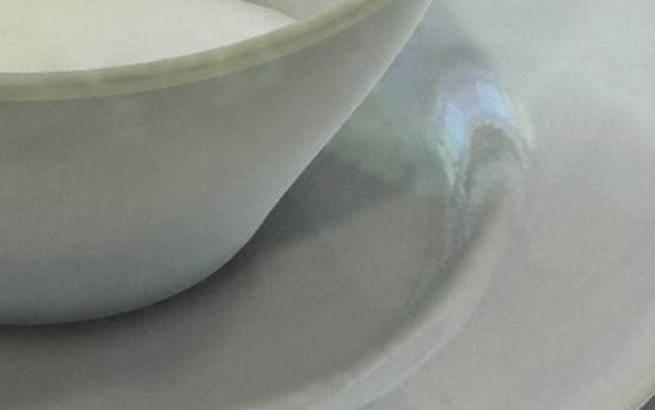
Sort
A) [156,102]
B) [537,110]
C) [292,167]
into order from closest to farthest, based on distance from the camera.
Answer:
[156,102]
[292,167]
[537,110]

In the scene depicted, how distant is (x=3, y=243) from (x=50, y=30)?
0.068 m

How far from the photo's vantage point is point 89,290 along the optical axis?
559mm

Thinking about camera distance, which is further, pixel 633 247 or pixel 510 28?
pixel 510 28

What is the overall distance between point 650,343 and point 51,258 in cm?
8.2

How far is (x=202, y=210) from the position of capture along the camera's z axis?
54.5cm

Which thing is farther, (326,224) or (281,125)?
(326,224)

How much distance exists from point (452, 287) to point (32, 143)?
83 mm

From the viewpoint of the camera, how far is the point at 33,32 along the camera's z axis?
0.602 meters

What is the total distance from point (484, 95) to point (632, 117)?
0.026 metres

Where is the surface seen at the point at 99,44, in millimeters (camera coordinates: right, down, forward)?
(-34, -24, 599)

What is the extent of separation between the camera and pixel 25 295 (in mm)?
558

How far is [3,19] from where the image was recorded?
1.979 ft

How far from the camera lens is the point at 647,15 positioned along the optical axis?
1.998 ft

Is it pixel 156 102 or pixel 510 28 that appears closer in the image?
pixel 156 102

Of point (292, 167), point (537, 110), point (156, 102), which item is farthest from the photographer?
point (537, 110)

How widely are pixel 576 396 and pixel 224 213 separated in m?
0.056

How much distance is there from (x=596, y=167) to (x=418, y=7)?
5.4 centimetres

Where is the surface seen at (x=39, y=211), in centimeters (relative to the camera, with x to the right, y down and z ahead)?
(-3.8, 0.1, 53.2)

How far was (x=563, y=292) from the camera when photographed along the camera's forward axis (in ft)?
1.837

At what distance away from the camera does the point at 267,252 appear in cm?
58.3

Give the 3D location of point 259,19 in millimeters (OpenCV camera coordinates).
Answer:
(-10, -28, 600)

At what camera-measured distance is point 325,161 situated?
601mm
